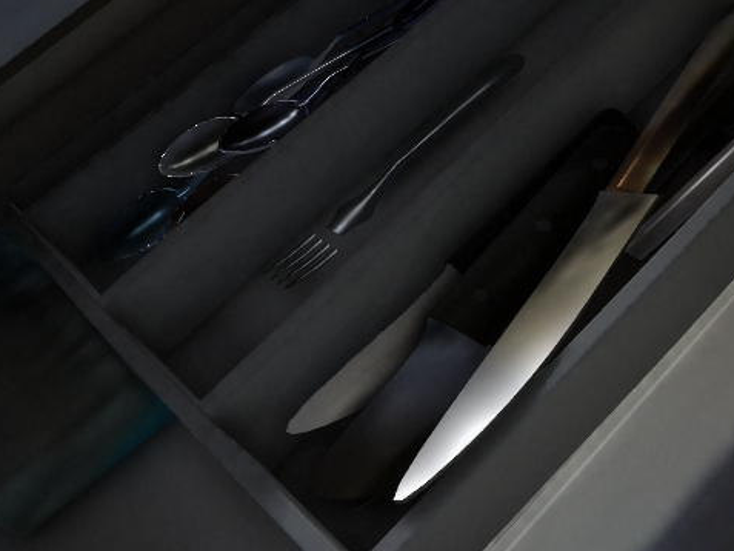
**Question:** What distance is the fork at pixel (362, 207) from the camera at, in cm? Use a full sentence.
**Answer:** Seen from the camera, the fork at pixel (362, 207) lies at a depth of 30.6 centimetres.

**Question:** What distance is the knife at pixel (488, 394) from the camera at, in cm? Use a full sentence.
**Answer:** Seen from the camera, the knife at pixel (488, 394) lies at a depth of 19.9 centimetres.

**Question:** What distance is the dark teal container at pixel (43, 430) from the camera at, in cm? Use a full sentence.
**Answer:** Seen from the camera, the dark teal container at pixel (43, 430) lies at a depth of 25.2 centimetres.

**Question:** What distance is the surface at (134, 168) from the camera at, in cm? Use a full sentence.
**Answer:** Seen from the camera, the surface at (134, 168) lies at a depth of 35.2 centimetres.

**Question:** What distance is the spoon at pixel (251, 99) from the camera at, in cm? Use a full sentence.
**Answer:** Seen from the camera, the spoon at pixel (251, 99) lies at a depth of 35.5 centimetres.

